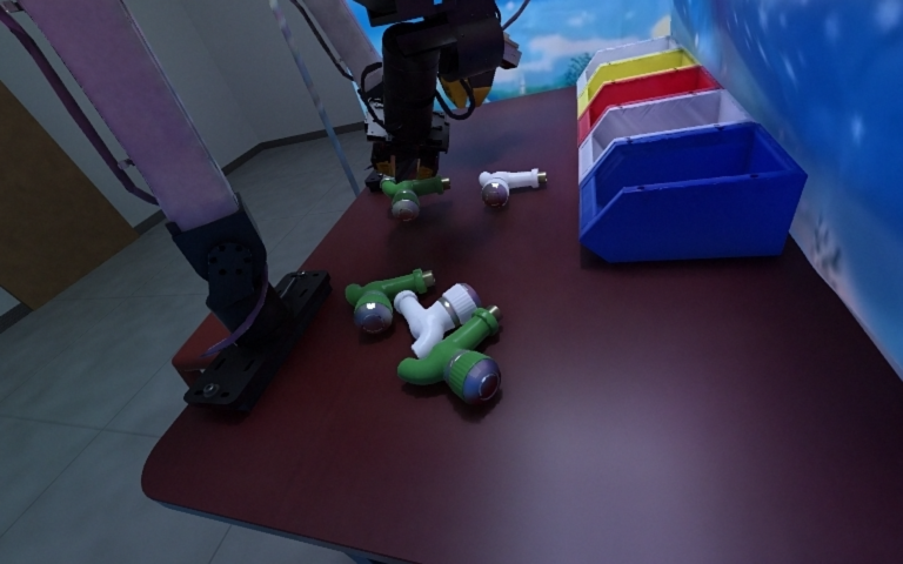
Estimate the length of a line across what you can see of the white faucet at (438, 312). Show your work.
Real size ≈ 7.4 cm
Endpoints: (409, 325), (478, 296)
Size in the image = √((478 − 409)² + (325 − 296)²) = 75 px
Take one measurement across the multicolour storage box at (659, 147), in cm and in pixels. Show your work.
Real size ≈ 22.3 cm
Endpoints: (578, 151), (778, 143)
Size in the image = √((778 − 578)² + (151 − 143)²) = 200 px
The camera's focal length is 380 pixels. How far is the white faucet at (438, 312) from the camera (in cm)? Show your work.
Depth = focal length × real size / size in the image = 380 × 7.4 / 75 = 37.5 cm
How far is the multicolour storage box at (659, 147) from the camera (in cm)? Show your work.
Depth = focal length × real size / size in the image = 380 × 22.3 / 200 = 42.4 cm
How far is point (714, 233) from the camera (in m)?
0.360
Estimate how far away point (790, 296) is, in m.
0.324
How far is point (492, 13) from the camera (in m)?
0.394
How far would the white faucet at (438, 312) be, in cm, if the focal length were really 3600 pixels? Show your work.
Depth = focal length × real size / size in the image = 3600 × 7.4 / 75 = 355.2 cm
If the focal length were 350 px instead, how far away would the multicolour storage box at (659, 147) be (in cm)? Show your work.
Depth = focal length × real size / size in the image = 350 × 22.3 / 200 = 39.0 cm
